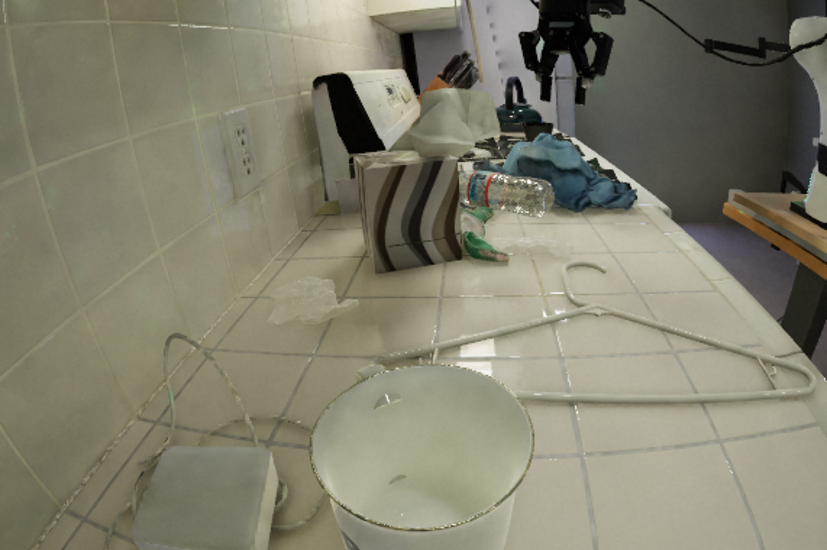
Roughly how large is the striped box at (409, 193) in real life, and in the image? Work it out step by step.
Real size: about 15.1 cm
Edge pixels: (404, 150), (418, 267)
Size in pixels = sqrt((418 - 404)^2 + (267 - 150)^2) = 118 px
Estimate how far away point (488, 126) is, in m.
0.54
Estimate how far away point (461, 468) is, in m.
0.22
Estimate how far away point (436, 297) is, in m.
0.46
